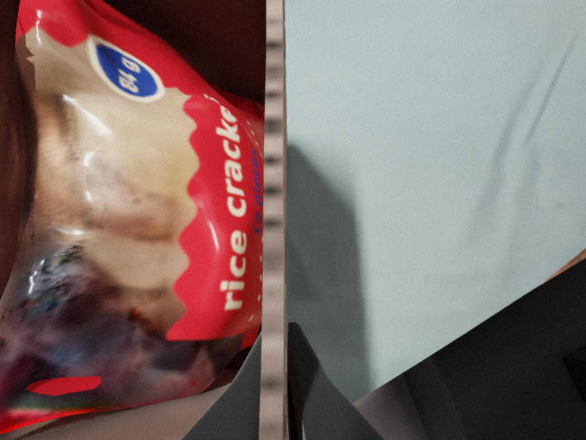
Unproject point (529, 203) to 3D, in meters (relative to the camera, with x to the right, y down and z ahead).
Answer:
(0.234, -0.017, 0.331)

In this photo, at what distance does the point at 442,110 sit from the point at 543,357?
540mm

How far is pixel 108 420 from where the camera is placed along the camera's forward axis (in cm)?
11.9

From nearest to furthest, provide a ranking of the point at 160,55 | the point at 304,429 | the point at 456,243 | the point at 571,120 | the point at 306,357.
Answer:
the point at 304,429, the point at 306,357, the point at 160,55, the point at 456,243, the point at 571,120

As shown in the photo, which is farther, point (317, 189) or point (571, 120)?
point (571, 120)

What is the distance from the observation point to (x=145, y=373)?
141 millimetres

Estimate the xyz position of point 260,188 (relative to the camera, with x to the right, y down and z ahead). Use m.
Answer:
(-0.017, -0.016, 0.171)

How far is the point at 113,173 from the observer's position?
12.7cm

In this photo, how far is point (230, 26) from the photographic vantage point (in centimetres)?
20.3

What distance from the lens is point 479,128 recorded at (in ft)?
1.138

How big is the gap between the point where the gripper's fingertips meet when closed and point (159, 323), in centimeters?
6.5

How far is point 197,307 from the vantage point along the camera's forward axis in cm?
13.8

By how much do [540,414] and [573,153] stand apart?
19.52 inches

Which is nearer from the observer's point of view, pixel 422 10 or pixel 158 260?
pixel 158 260

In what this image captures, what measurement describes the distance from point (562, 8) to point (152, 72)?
48.2 centimetres

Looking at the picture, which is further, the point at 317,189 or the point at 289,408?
the point at 317,189

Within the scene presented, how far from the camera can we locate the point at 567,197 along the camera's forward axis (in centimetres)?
33.5

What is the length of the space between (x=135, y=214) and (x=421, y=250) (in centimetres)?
25.9

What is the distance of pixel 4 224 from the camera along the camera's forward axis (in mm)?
133

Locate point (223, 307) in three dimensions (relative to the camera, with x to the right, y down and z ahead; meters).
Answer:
(-0.029, 0.037, 0.139)

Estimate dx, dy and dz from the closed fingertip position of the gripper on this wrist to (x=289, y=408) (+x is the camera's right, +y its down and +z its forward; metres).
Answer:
(0.003, 0.014, -0.017)

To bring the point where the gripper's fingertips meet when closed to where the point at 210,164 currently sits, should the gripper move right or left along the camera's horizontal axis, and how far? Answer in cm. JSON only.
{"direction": "left", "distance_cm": 3.2}

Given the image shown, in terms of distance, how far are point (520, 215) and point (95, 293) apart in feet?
1.181

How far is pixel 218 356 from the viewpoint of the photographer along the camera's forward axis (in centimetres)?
16.0

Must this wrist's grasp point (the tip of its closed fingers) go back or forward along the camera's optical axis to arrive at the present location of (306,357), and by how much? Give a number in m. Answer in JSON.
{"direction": "back", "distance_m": 0.027}

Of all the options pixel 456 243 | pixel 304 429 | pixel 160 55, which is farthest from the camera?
pixel 456 243

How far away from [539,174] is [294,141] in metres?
0.251
